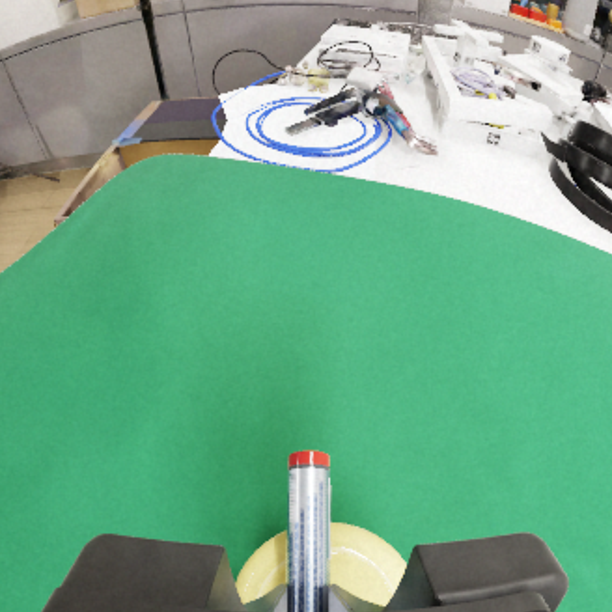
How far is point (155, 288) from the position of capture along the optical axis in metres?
0.344

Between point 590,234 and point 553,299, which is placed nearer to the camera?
point 553,299

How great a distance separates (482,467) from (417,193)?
29.6cm

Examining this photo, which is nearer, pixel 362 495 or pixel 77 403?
pixel 362 495

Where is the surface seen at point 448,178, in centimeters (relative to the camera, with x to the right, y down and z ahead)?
(18.1, -16.7, 48.5)

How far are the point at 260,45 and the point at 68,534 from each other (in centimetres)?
149.4

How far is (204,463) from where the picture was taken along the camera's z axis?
0.258m

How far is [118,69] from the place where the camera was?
132.4 centimetres

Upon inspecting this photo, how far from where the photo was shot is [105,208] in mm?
421

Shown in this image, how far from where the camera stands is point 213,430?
0.273 meters

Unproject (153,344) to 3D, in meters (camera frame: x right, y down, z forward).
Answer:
(-0.123, 0.029, 0.312)

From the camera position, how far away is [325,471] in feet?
0.486

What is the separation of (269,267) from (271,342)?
79mm

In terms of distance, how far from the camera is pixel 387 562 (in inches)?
5.83

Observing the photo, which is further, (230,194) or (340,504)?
(230,194)

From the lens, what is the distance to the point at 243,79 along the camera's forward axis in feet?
4.458

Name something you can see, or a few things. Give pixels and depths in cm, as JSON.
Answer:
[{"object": "marker", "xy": [303, 512], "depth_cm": 13.6}]

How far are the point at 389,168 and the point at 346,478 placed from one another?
38.3 cm
